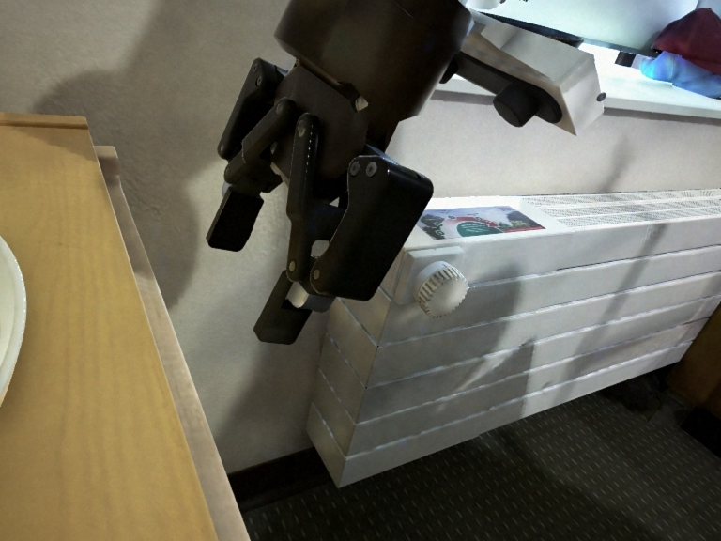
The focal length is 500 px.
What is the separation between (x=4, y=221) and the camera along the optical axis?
23.5 centimetres

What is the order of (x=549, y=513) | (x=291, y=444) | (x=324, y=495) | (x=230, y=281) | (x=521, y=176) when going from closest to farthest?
(x=230, y=281) → (x=521, y=176) → (x=291, y=444) → (x=324, y=495) → (x=549, y=513)

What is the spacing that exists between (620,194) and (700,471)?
0.774 meters

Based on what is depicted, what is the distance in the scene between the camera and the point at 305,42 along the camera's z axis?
0.639ft

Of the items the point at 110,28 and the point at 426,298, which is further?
the point at 426,298

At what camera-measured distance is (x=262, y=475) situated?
871 millimetres

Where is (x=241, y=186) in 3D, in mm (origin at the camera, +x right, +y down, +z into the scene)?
(-66, -46, 278)

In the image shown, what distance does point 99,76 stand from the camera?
43.9cm

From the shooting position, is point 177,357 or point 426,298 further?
point 426,298

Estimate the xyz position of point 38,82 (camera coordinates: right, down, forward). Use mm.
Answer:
(-268, -157, 420)

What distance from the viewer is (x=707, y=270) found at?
1.066 meters

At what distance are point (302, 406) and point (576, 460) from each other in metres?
0.722

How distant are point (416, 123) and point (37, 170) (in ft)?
1.488

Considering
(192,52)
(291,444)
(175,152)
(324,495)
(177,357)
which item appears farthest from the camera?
(324,495)

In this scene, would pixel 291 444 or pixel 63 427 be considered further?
pixel 291 444

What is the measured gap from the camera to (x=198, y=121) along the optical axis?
1.644 feet

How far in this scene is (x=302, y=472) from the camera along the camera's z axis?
92.8 centimetres

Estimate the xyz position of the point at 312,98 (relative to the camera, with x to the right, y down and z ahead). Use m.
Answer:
(-0.022, -0.078, 0.228)

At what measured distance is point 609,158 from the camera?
0.883 metres

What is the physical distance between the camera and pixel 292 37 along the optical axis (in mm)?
197

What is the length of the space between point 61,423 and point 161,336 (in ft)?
0.285

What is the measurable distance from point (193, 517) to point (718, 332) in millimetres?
1411

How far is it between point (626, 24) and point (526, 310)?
0.876 meters
